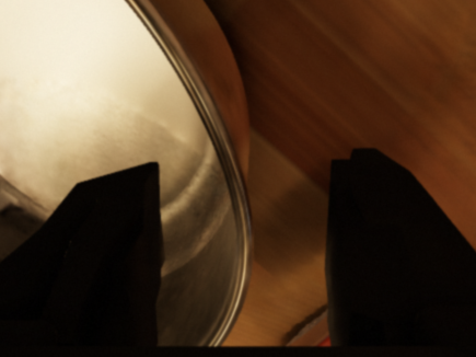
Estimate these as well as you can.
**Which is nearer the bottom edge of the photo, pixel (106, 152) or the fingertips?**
The fingertips are nearer the bottom of the photo than pixel (106, 152).

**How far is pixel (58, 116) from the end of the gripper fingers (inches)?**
Estimated at 3.2in.

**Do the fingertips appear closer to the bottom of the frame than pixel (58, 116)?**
Yes.

